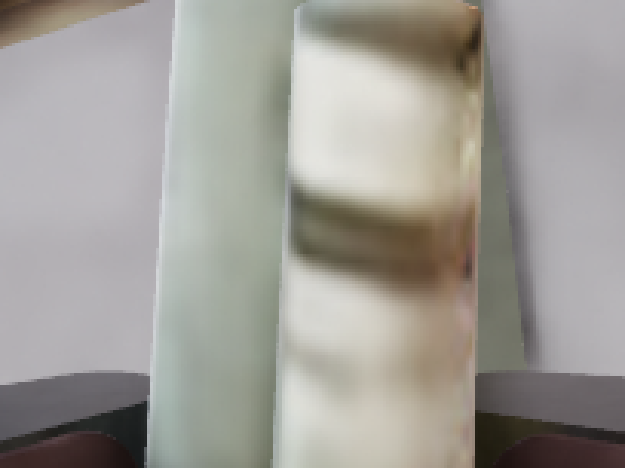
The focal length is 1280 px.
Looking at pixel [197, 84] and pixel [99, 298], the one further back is pixel [99, 298].
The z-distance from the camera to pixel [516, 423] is 6.3 in.
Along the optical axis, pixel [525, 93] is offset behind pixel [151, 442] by 10.2 in.
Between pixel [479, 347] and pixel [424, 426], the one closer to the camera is pixel [424, 426].
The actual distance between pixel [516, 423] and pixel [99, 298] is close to 11.1 in.
